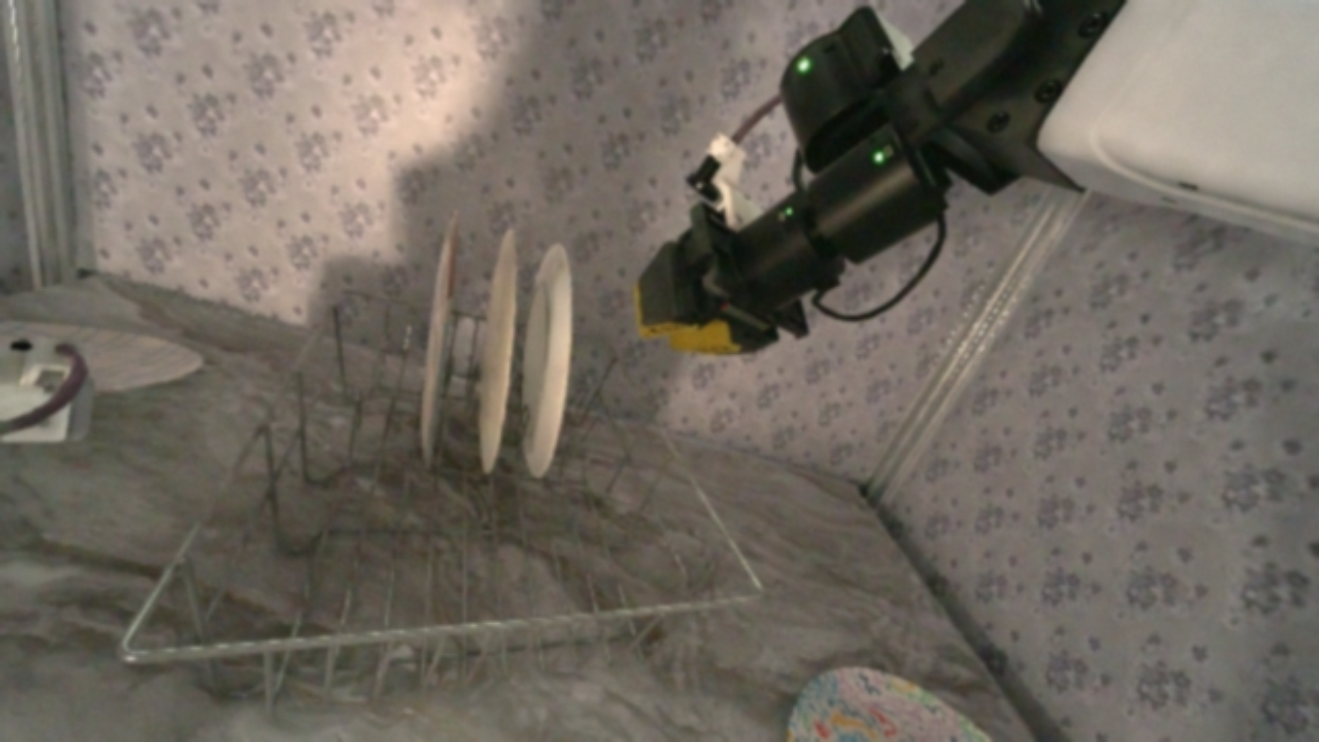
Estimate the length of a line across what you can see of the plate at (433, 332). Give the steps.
Actual span ≈ 21.3 cm
Opposite edges: (424, 462), (451, 216)
Span in the image = √((451 − 424)² + (462 − 216)²) = 247 px
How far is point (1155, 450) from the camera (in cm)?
51.6
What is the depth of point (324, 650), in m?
0.322
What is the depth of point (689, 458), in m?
0.713
